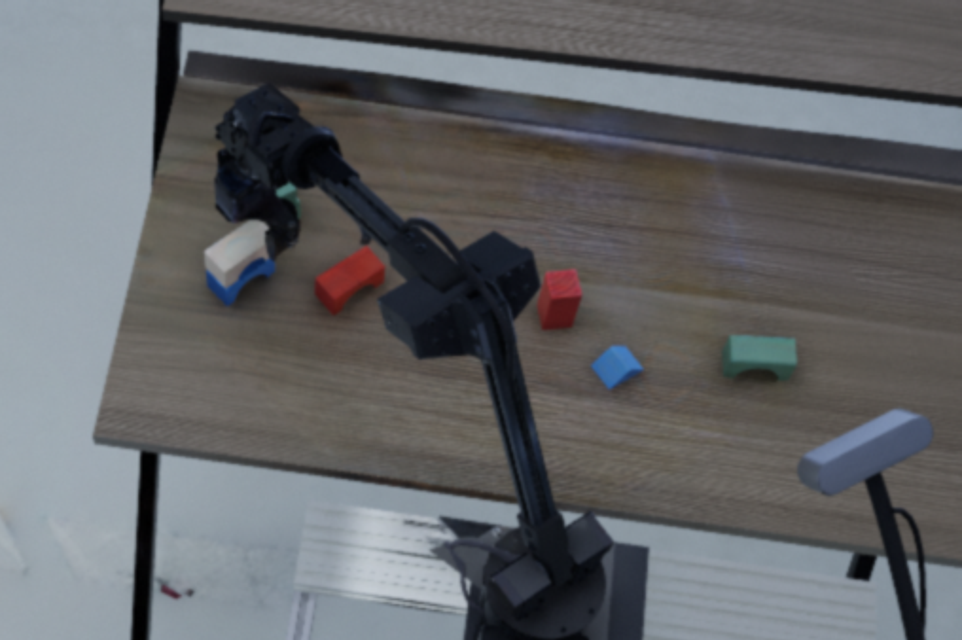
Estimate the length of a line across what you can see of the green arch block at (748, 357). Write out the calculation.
Real size ≈ 6.7 cm
Opposite edges: (721, 356), (796, 359)
Apparent size = sqrt((796 - 721)^2 + (359 - 356)^2) = 75 px
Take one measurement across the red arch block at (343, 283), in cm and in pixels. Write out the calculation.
Real size ≈ 6.7 cm
Opposite edges: (320, 299), (380, 259)
Apparent size = sqrt((380 - 320)^2 + (299 - 259)^2) = 72 px
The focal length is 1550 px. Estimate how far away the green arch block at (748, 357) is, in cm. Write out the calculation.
Depth = focal length * real size / apparent size = 1550 * 6.7 / 75 = 138.5 cm
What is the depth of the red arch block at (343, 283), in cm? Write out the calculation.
Depth = focal length * real size / apparent size = 1550 * 6.7 / 72 = 144.2 cm
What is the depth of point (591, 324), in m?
1.456
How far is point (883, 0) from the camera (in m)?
1.459
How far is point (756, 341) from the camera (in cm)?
141.8
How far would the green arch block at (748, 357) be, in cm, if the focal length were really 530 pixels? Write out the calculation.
Depth = focal length * real size / apparent size = 530 * 6.7 / 75 = 47.3 cm
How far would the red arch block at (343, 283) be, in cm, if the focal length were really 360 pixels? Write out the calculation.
Depth = focal length * real size / apparent size = 360 * 6.7 / 72 = 33.5 cm
